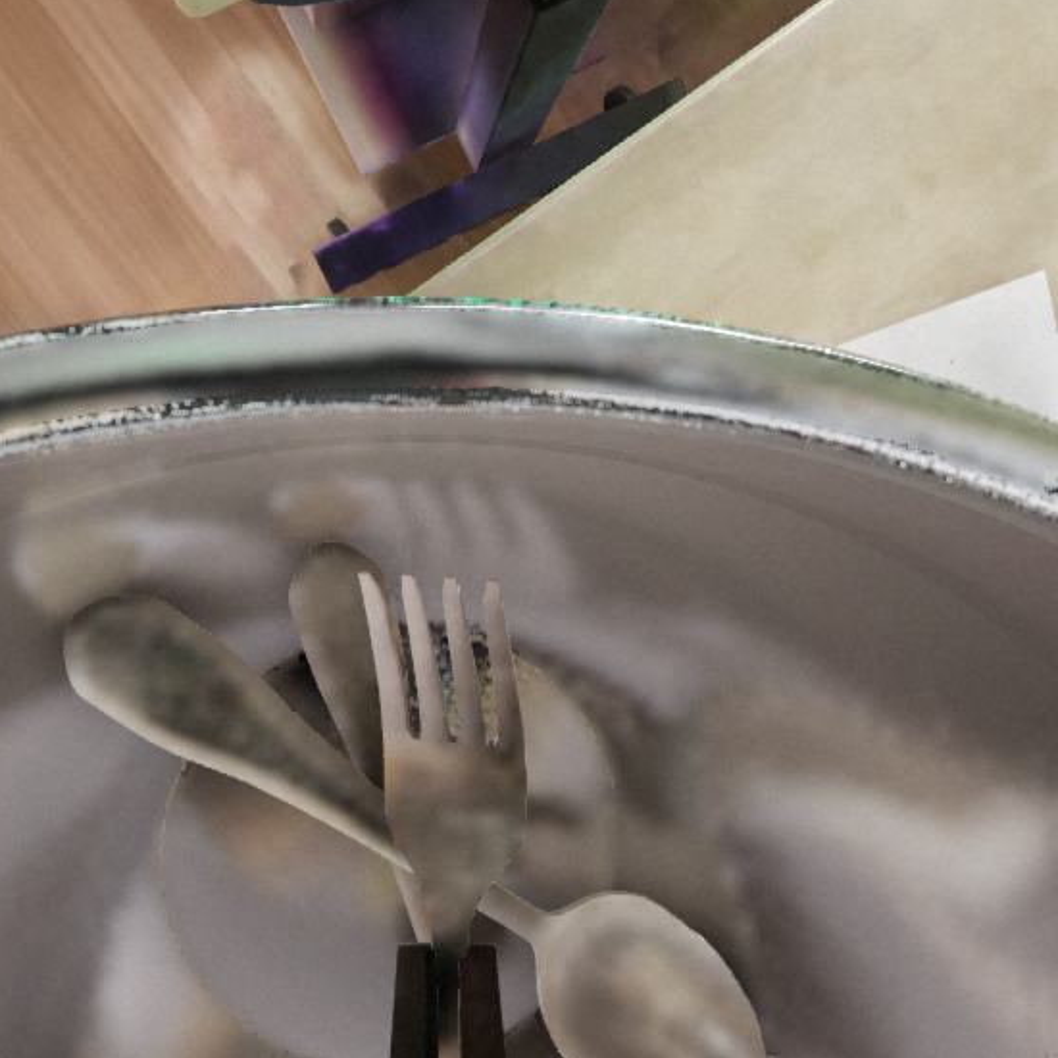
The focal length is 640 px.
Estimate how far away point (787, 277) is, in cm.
18.6
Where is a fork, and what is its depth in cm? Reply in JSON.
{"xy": [464, 803], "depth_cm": 11.6}
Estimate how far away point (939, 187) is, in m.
0.19
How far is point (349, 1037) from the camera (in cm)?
18.1
